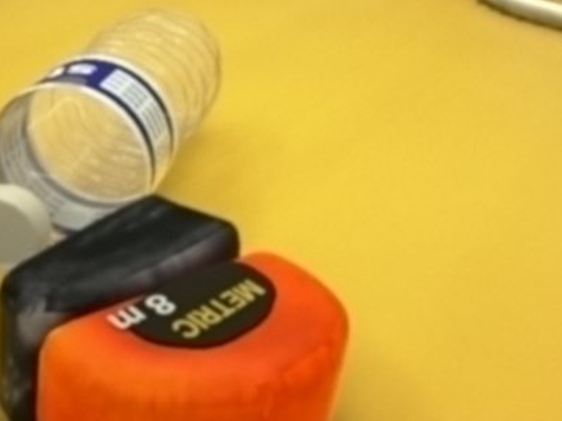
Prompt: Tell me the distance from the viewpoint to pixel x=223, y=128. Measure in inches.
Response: 17.8 inches

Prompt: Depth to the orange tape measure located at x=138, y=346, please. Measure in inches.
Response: 8.7 inches

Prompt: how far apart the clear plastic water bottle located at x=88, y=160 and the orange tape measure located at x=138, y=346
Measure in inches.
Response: 3.7 inches

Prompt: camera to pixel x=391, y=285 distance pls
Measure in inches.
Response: 13.3 inches

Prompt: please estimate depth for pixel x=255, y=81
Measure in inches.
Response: 20.6 inches

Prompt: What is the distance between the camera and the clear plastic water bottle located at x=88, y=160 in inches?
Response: 11.5 inches

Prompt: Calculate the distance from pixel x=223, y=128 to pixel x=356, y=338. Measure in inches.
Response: 7.1 inches

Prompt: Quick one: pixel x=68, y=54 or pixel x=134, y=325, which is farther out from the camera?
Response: pixel x=68, y=54

